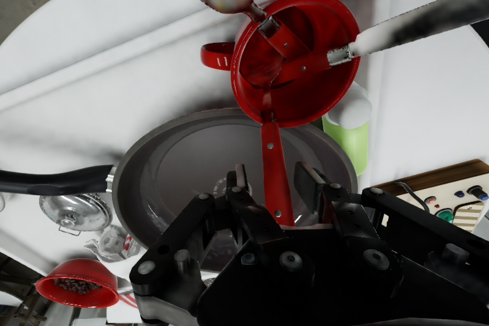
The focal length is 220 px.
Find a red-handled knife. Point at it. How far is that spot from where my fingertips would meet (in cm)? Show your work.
Where the fingertips would meet: pixel (268, 174), depth ≈ 16.7 cm
Red-handled knife: pixel (448, 10), depth ≈ 10.7 cm
Forward = object depth - fingertip depth = 10.7 - 16.7 = -6.0 cm
Right of the fingertips ≈ 7.6 cm
Down from the fingertips ≈ -8.5 cm
Distance = √(forward² + right² + down²) = √((-6.0)² + 7.6² + (-8.5)²) = 12.9 cm
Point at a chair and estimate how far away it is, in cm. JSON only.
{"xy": [10, 295], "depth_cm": 135.3}
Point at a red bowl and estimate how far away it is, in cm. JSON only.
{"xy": [72, 298], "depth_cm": 49.6}
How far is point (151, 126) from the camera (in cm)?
27.1
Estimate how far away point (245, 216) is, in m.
0.09
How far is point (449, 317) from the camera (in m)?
0.06
